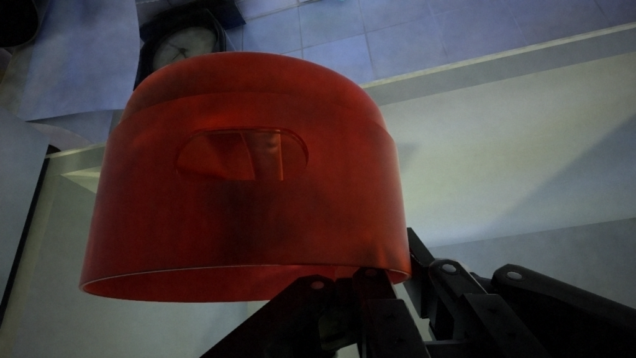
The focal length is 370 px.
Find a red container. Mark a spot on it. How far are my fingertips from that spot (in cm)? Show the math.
Where the fingertips would meet: at (383, 248), depth: about 16.9 cm
Red container: at (299, 200), depth: about 10.0 cm
Ahead = object depth - fingertip depth = 10.0 - 16.9 = -6.9 cm
Right of the fingertips: about -3.5 cm
Down from the fingertips: about -2.6 cm
Distance = sqrt(ahead^2 + right^2 + down^2) = sqrt((-6.9)^2 + (-3.5)^2 + (-2.6)^2) = 8.2 cm
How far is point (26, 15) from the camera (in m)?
0.59
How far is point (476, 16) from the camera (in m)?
0.58
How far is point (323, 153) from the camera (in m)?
0.11
